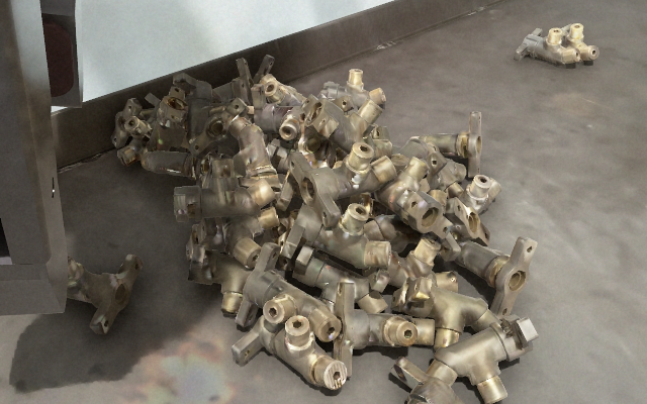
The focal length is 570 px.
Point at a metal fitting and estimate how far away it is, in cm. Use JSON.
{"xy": [98, 294], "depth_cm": 23.9}
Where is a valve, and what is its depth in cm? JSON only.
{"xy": [232, 199], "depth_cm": 23.8}
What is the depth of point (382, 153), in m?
0.252
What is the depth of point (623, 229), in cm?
28.8
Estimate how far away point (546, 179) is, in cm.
32.1
